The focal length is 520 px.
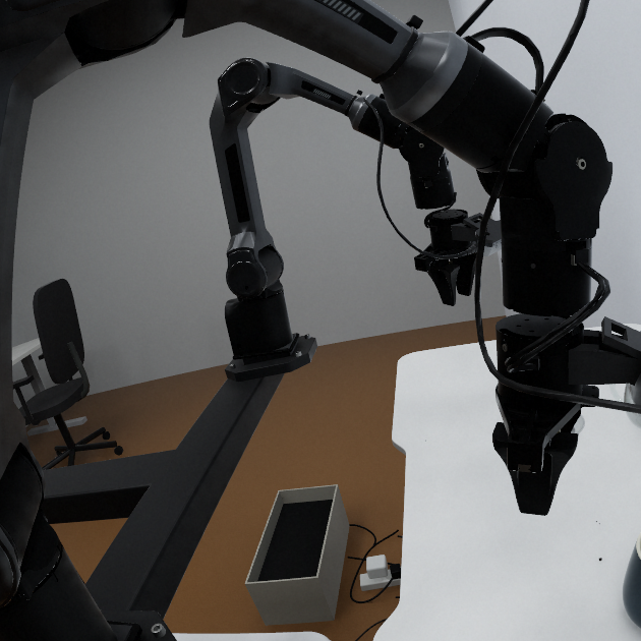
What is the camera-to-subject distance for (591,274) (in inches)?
10.13

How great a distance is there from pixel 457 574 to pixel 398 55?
0.50 meters

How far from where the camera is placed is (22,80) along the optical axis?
0.19 m

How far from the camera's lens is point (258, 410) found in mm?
725

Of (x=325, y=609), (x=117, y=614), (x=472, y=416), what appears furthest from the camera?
(x=325, y=609)

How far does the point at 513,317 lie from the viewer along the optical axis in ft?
1.07

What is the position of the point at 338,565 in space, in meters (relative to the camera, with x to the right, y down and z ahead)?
(0.051, 0.777, 1.513)

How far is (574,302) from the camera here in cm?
27.8

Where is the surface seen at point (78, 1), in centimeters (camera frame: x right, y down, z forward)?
(-9.3, -12.9, 16.2)

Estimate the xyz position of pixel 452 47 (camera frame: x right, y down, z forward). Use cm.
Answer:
(6.0, -13.7, 22.5)

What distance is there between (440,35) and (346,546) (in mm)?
1702

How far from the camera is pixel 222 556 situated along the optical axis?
176.7cm

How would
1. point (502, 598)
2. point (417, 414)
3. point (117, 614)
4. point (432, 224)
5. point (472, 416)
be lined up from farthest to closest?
point (417, 414)
point (472, 416)
point (432, 224)
point (502, 598)
point (117, 614)

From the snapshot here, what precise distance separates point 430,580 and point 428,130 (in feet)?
1.51

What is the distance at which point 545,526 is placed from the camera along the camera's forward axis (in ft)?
1.75

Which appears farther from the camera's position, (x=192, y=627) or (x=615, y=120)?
(x=192, y=627)

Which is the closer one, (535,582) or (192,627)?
(535,582)

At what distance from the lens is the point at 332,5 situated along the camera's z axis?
0.21 m

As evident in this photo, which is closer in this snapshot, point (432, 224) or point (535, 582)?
point (535, 582)

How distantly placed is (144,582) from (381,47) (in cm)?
41.1

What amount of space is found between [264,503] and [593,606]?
179.9cm

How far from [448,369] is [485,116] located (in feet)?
2.81

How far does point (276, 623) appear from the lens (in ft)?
4.49
